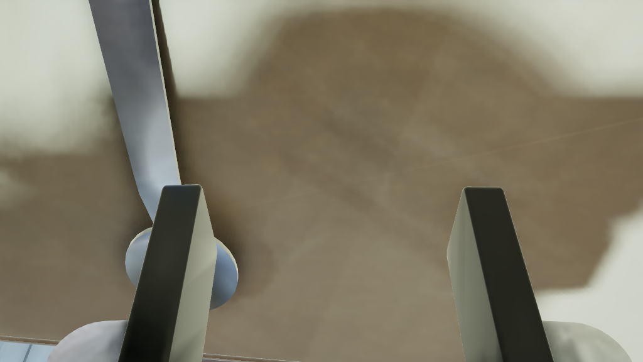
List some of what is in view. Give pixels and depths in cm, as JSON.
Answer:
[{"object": "spoon", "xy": [152, 122], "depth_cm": 13.3}]

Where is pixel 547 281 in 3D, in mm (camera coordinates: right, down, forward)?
(79, 35, 194)

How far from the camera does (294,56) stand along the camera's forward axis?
0.130 meters

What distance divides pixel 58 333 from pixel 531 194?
180mm

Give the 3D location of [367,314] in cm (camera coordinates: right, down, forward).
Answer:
(1.7, 5.0, 20.8)

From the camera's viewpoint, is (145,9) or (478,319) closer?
(478,319)

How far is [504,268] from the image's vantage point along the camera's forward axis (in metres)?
0.089

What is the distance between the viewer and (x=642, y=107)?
0.464 feet

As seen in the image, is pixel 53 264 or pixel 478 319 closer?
pixel 478 319

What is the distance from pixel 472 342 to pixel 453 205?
7.5cm

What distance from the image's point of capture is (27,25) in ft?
0.407

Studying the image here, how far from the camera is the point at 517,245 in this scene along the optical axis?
92 mm

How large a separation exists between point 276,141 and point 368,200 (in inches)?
1.37

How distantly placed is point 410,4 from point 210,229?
65 mm

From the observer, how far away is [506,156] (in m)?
0.153

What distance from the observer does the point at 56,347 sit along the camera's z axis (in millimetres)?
82

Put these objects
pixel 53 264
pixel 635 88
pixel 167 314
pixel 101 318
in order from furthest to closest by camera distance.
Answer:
pixel 101 318, pixel 53 264, pixel 635 88, pixel 167 314

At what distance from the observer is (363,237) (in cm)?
17.6
